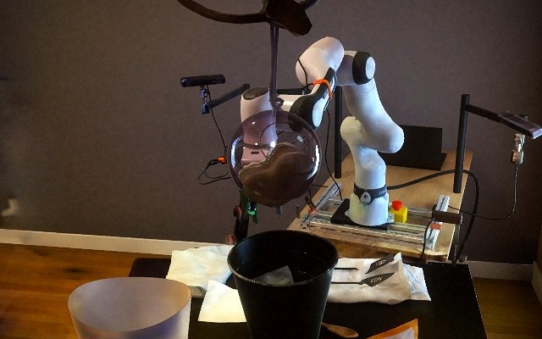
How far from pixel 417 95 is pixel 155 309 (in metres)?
2.025

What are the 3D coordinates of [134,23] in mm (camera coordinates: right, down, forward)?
(-738, -789, 3044)

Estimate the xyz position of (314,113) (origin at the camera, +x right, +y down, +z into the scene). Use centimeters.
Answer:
(11.0, -14.0, 141.9)

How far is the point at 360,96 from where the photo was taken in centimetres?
187.0

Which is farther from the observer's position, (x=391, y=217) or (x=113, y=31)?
(x=113, y=31)

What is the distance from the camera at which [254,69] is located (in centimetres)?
300.8

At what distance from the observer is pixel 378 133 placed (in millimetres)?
1921

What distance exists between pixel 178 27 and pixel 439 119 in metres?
1.460

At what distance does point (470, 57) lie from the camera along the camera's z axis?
9.121ft

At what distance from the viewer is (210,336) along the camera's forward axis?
5.134 ft

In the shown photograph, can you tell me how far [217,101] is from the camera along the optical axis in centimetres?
226.8

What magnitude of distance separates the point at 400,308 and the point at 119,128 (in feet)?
7.088

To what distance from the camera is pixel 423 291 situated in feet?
5.648

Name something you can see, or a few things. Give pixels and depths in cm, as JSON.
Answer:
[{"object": "white paper napkin", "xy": [228, 307], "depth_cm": 169.0}, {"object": "black bucket", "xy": [279, 314], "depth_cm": 135.6}, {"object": "wooden spoon", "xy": [348, 332], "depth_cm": 155.3}]

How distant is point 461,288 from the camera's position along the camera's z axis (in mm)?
1750

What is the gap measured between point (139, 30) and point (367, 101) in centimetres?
164.9

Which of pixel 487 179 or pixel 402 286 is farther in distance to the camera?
pixel 487 179

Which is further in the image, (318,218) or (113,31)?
(113,31)
